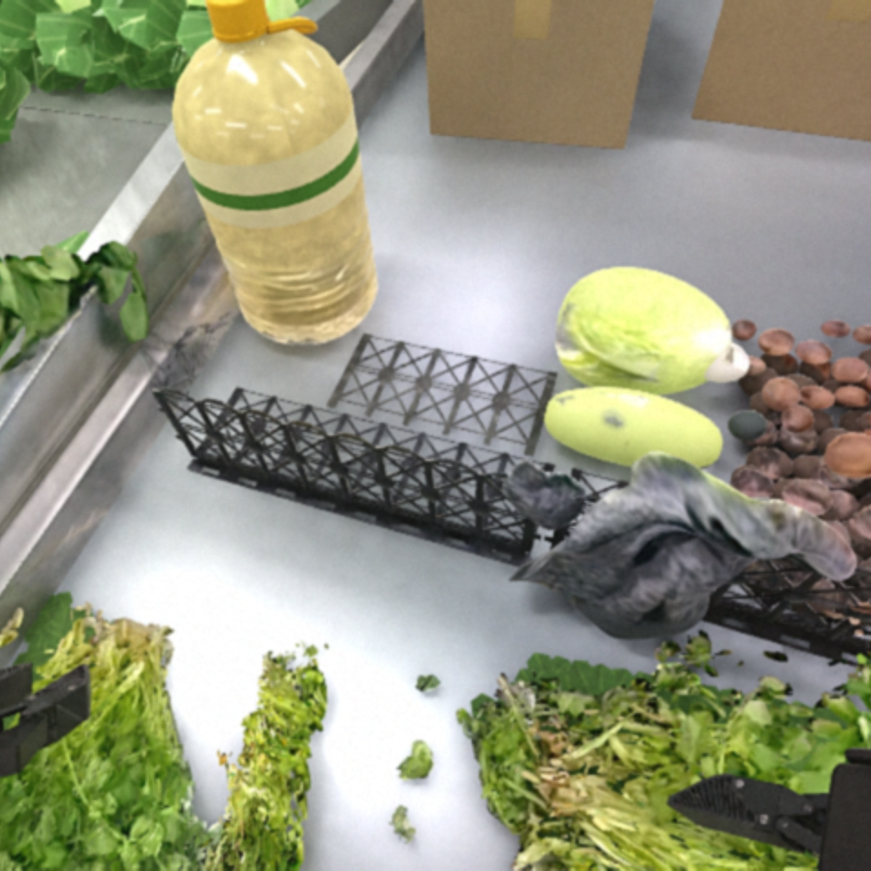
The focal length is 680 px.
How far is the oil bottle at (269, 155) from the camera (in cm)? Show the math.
True size ≈ 29.5 cm
Edge pixels: (253, 40), (296, 344)
Size in pixels = √((296 − 253)² + (344 − 40)²) = 307 px
Distance = focal length × true size / size in pixels = 680 × 29.5 / 307 = 65.3 cm
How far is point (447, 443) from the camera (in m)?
0.688
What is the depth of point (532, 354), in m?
0.743
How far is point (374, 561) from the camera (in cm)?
62.1
